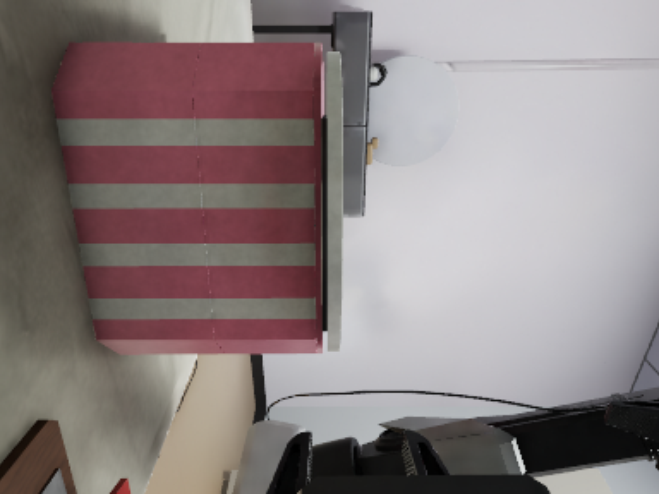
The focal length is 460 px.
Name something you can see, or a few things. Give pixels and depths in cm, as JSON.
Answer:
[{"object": "hat box", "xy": [206, 163], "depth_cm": 25.1}]

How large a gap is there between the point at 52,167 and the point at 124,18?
15.0 centimetres

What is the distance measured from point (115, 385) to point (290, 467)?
22.0 cm

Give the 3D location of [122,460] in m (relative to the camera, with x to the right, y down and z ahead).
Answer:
(-0.147, 0.152, 0.324)

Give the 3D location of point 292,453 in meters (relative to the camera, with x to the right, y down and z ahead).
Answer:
(-0.012, 0.067, 0.148)

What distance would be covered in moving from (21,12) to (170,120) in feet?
0.264

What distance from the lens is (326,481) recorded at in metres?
0.052

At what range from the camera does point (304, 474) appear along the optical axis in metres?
0.133

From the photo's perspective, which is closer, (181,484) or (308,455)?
(308,455)

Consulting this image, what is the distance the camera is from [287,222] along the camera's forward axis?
0.860 feet

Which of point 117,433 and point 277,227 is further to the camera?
point 117,433

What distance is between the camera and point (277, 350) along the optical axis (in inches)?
12.22

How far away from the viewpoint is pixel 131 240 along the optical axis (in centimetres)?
26.5

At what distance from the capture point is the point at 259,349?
1.004ft

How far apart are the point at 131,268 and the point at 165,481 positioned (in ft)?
5.169

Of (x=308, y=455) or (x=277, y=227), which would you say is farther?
(x=277, y=227)

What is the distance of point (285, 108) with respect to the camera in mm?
243

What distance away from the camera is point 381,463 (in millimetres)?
474
